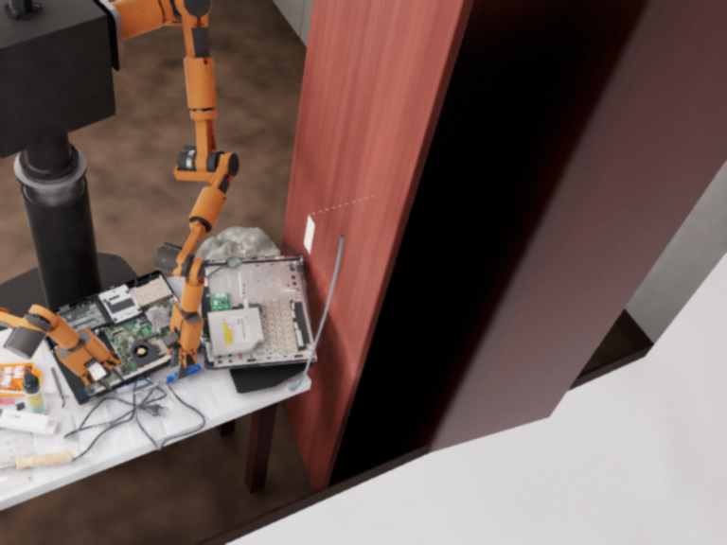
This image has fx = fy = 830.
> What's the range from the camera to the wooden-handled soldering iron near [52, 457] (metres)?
Approximately 1.84 m
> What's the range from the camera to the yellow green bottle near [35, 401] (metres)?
Approximately 1.87 m
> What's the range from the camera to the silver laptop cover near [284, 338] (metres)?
Approximately 2.08 m
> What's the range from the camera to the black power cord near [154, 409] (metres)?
Approximately 1.97 m
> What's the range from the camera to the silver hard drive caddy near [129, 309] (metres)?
Approximately 2.12 m
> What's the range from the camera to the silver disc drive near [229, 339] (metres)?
Approximately 2.04 m
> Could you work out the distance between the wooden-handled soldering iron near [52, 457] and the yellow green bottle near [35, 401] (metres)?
Approximately 0.13 m
